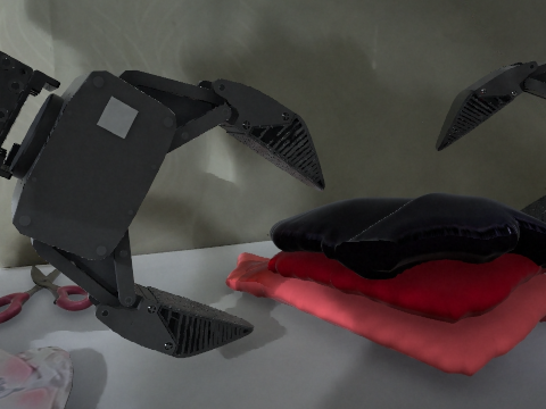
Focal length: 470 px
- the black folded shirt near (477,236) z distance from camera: 28.6 cm
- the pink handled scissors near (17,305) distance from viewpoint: 37.2 cm
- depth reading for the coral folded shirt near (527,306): 28.7 cm
